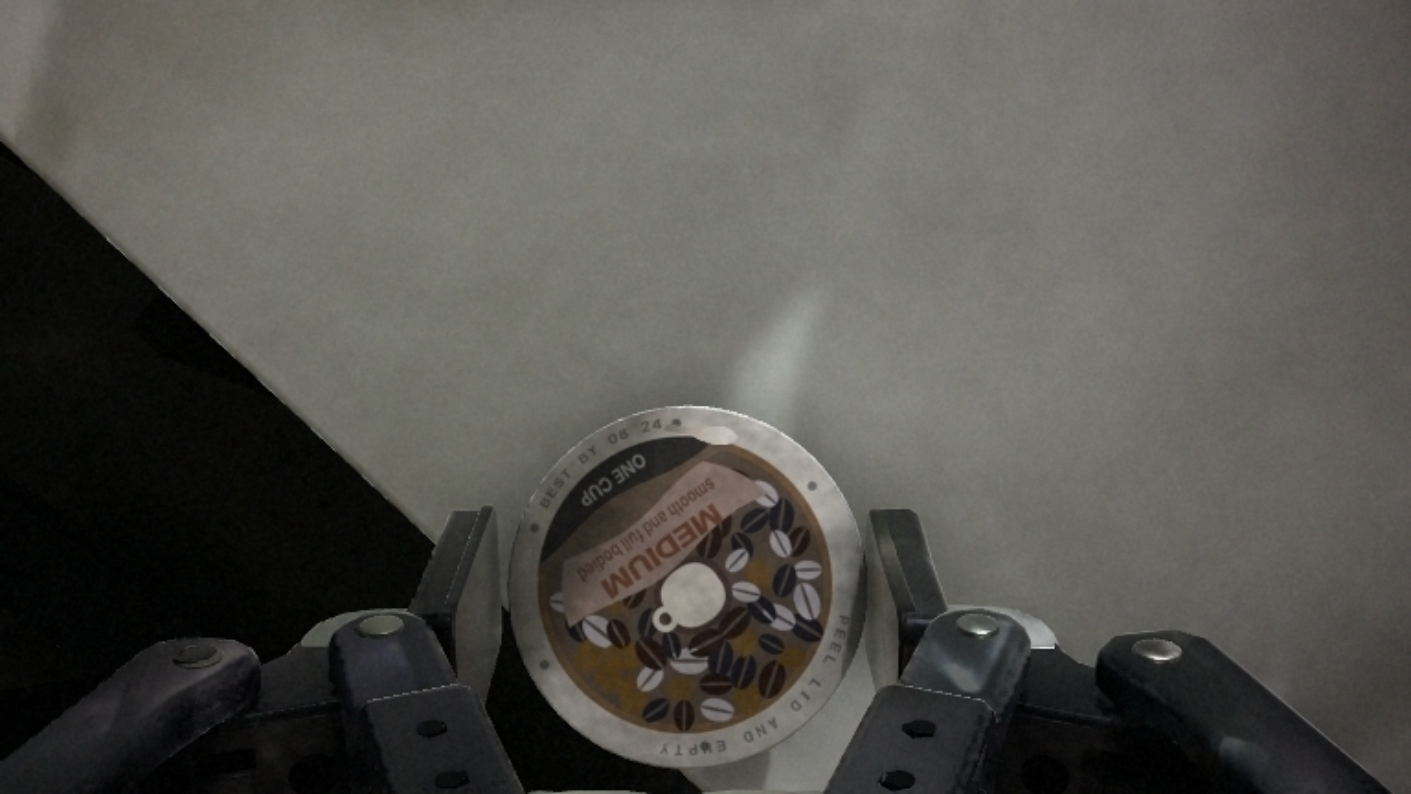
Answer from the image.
Question: Would you mind estimating how wide the white coffee pod is? Give it in cm. Reply in plain English.
Answer: 5.0 cm

